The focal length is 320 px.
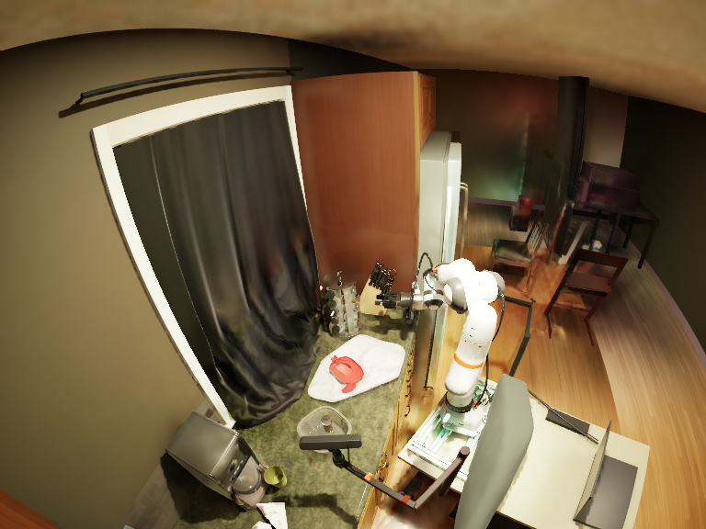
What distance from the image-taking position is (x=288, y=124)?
1.321 m

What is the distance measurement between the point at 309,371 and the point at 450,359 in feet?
5.152

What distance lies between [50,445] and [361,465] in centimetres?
104.6

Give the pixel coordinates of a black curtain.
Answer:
(202, 210)

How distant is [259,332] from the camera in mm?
1299

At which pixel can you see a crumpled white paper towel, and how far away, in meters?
(272, 513), 0.858 meters

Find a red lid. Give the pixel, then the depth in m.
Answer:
(345, 370), 1.451 m

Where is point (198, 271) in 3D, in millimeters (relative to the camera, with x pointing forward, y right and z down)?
(956, -508, 23)

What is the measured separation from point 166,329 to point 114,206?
0.406m

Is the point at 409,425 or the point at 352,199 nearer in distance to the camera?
the point at 352,199

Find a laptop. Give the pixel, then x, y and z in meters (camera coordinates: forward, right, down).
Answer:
(608, 512), at (0.705, 1.050, 1.020)

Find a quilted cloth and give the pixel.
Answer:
(383, 369)

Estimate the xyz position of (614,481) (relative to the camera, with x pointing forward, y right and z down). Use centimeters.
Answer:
(80.5, 113.9, 94.7)

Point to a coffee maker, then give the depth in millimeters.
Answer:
[199,433], 818 millimeters

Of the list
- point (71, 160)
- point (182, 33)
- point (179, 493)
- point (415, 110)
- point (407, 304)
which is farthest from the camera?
point (407, 304)

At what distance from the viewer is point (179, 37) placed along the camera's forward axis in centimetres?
68.7

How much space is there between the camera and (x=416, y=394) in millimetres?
2316

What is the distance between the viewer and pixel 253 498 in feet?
2.962

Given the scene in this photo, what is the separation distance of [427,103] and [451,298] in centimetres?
116.9

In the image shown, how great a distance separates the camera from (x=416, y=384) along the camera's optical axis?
88.64 inches

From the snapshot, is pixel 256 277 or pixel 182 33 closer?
pixel 182 33

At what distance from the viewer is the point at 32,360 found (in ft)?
1.379

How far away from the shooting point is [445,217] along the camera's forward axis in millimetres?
1500
